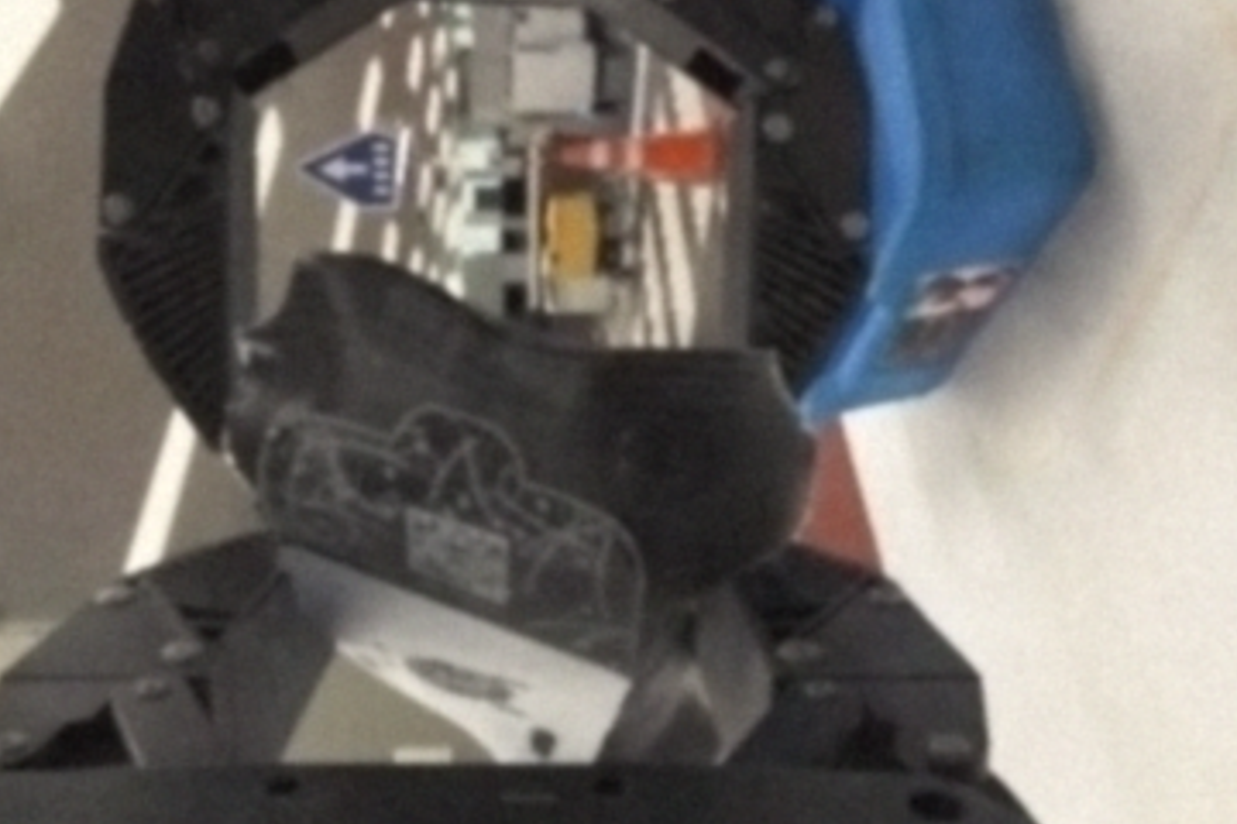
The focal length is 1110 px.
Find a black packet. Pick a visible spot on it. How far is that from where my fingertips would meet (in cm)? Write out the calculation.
Where the fingertips would meet: pixel (515, 572), depth ≈ 20.4 cm
Black packet: pixel (362, 427), depth ≈ 14.2 cm
Forward = object depth - fingertip depth = 14.2 - 20.4 = -6.2 cm
Right of the fingertips ≈ -1.7 cm
Down from the fingertips ≈ -3.3 cm
Total distance = √(forward² + right² + down²) = √((-6.2)² + (-1.7)² + (-3.3)²) = 7.2 cm
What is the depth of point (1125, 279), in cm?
39.2
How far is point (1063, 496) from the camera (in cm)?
43.6
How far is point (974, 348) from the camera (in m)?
0.52
